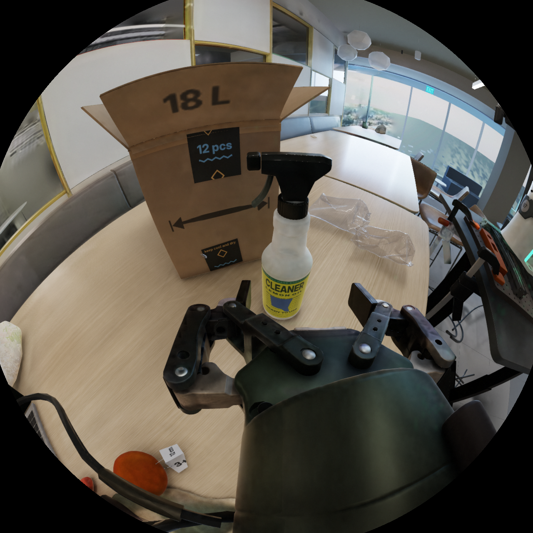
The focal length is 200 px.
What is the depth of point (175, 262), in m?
0.331
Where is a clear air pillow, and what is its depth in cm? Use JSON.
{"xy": [396, 252], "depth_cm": 34.0}
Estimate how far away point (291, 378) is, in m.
0.066
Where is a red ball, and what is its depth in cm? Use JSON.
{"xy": [172, 454], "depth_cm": 13.9}
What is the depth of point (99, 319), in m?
0.294
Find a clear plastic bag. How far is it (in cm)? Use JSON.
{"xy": [330, 211], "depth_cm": 43.5}
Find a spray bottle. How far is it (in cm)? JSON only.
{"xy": [289, 274], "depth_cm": 22.6}
